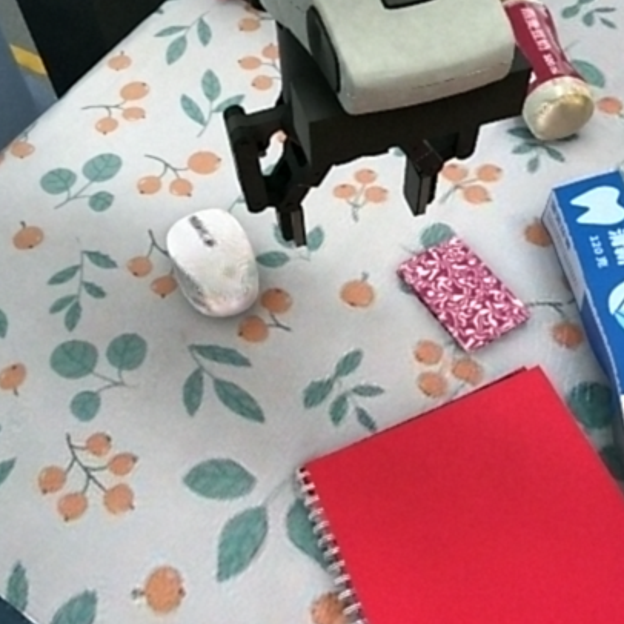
* **Euclidean distance the red spiral notebook seen at x=527, y=604 to the surface at x=392, y=13:** 326 mm
* **sensor-to-red spiral notebook seen at x=527, y=604 distance:** 415 mm
* **the white computer mouse seen at x=215, y=278 camera distance:** 529 mm
* **the surface at x=592, y=469 vs the playing card seen at x=461, y=285 nearer:** the surface at x=592, y=469
